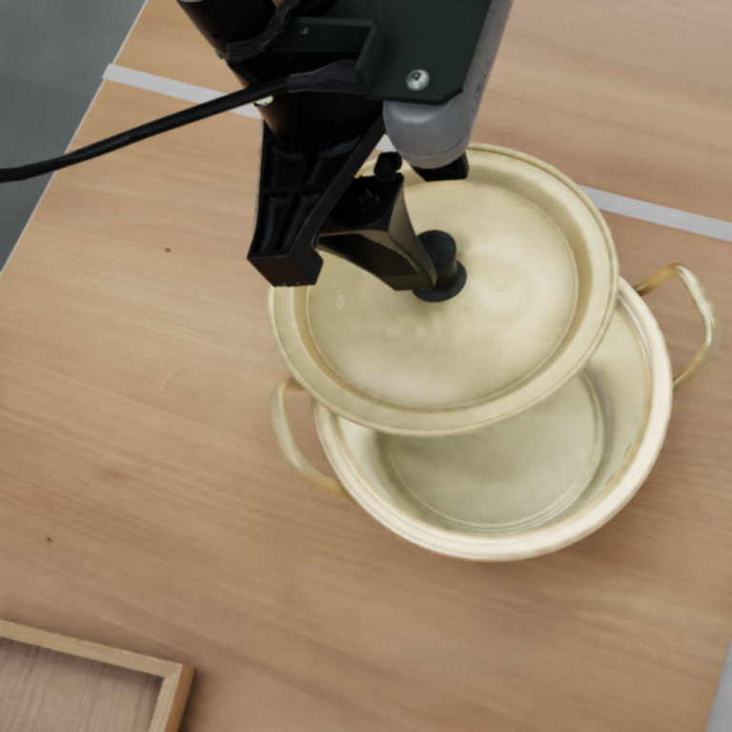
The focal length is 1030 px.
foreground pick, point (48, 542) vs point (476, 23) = point (476, 23)
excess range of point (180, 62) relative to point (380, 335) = 16.8 cm
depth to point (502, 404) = 45.6 cm
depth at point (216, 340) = 58.2 cm
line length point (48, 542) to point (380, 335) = 22.0 cm
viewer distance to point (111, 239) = 61.3 cm
